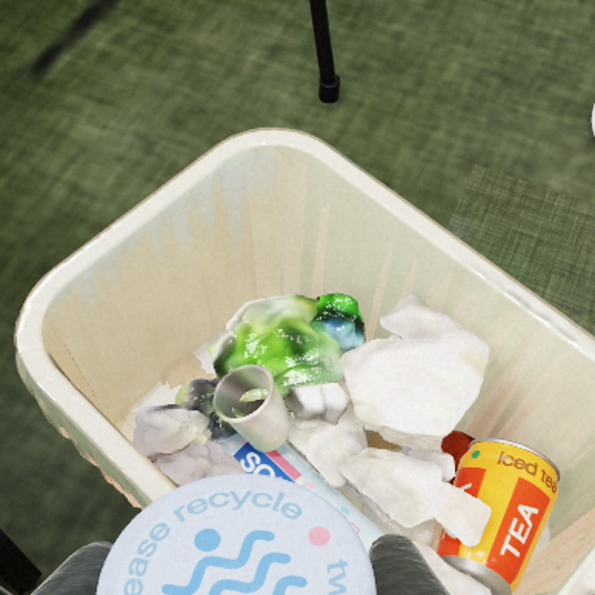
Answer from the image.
Input: In terms of depth, which comes first from the camera: the crumpled white paper at pixel [388, 398] or pixel [511, 129]?
Output: The crumpled white paper at pixel [388, 398]
Input: Given 40 cm, is the crumpled green trash at pixel [260, 348] nearer the camera than that?
Output: No
Input: For this photo, is pixel [43, 429] or the crumpled tissue at pixel [337, 455] closer to the camera?
Output: The crumpled tissue at pixel [337, 455]
Input: Which object has the greater depth, pixel [555, 240] or pixel [429, 53]?
Output: Pixel [429, 53]
